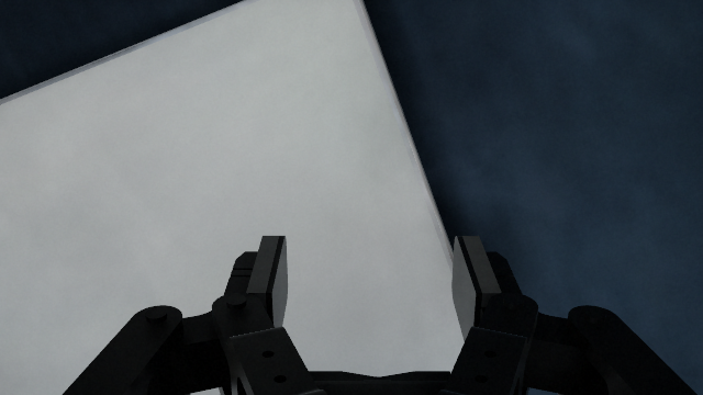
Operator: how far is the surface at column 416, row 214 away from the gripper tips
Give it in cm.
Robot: Roughly 4 centimetres
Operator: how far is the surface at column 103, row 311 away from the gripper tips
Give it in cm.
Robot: Roughly 14 centimetres
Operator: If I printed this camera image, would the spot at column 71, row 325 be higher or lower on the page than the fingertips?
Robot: Lower
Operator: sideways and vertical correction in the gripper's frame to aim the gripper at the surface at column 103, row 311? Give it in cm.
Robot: Left 11 centimetres / down 5 centimetres
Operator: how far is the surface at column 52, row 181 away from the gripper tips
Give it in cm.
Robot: Roughly 14 centimetres
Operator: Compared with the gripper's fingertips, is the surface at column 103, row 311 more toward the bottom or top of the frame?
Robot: Bottom
